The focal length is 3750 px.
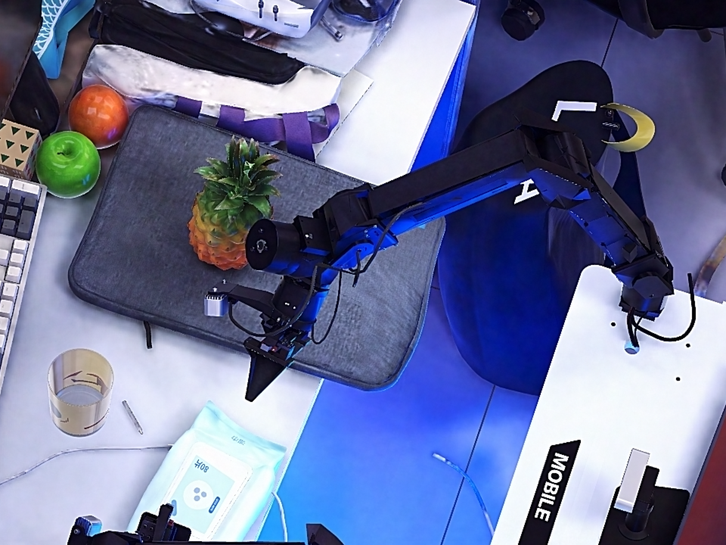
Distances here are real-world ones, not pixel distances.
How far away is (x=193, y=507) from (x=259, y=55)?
0.657m

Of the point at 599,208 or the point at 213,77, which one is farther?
the point at 213,77

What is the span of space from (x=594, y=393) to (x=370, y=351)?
0.283 metres

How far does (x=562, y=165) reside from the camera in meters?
4.354

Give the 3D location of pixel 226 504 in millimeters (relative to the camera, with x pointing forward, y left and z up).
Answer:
(4475, 163, -277)

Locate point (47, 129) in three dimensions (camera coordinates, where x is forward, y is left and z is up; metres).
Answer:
(4.732, 0.399, 0.180)

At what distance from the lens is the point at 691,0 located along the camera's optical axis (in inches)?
209.20

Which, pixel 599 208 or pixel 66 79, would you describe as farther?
pixel 66 79

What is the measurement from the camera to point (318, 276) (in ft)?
14.518

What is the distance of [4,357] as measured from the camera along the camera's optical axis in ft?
14.999

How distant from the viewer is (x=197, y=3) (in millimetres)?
4841

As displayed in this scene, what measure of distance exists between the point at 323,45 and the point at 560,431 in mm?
615

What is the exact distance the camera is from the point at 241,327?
4.409 metres

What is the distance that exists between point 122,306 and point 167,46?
37.2cm

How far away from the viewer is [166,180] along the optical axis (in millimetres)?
4708

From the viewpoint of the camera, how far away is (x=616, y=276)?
15.013 ft

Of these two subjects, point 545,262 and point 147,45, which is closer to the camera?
point 147,45

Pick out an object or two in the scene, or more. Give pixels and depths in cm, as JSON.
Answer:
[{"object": "black cloth bag", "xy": [151, 38], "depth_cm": 479.2}, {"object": "clear cup", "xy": [69, 373], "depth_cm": 455.3}, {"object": "curved strip", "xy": [715, 256], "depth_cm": 561.5}, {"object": "pineapple", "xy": [234, 191], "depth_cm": 455.3}]
